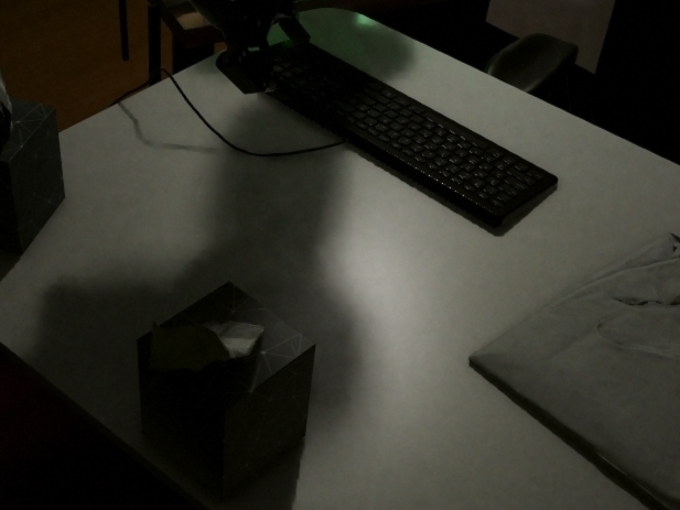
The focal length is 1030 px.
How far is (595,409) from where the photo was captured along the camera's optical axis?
0.986 metres

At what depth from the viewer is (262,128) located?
132.0cm

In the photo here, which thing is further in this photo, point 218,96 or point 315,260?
point 218,96

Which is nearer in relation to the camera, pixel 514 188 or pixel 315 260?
pixel 315 260

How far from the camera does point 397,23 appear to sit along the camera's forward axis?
5.516 ft

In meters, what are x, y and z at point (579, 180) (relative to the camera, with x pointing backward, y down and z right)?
(-1.300, -0.094, 0.301)

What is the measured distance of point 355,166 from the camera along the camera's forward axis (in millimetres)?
1277

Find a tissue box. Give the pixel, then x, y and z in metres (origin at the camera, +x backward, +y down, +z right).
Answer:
[27, 173], at (-1.065, -0.085, -0.325)

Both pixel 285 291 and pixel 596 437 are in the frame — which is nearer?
pixel 596 437

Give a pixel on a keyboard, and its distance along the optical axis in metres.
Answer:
(465, 172), 1.260 metres

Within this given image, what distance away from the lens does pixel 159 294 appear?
1.076 m

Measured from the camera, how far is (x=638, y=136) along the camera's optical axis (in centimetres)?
182.3

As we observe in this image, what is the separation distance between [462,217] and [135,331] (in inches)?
16.38

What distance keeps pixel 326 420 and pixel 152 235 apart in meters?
0.317

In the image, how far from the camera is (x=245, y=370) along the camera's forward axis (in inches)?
33.22

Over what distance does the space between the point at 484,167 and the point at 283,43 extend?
0.374 meters

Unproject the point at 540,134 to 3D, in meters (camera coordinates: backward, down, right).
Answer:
(-1.368, -0.159, 0.266)

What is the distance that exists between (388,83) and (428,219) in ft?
0.970

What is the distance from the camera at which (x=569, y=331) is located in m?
1.065
